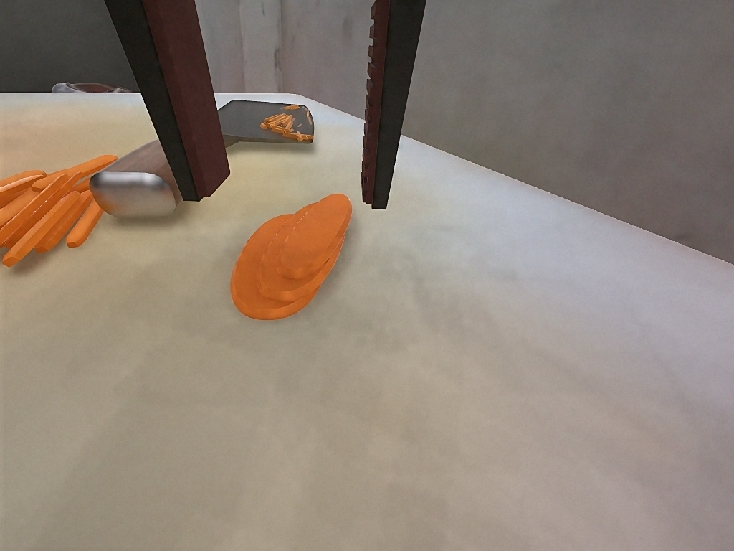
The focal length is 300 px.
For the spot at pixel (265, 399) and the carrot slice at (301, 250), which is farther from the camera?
carrot slice at (301, 250)
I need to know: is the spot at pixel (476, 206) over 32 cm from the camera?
no
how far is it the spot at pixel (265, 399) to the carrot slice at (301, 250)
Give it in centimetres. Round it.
5
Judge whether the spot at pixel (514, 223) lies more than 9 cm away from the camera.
yes
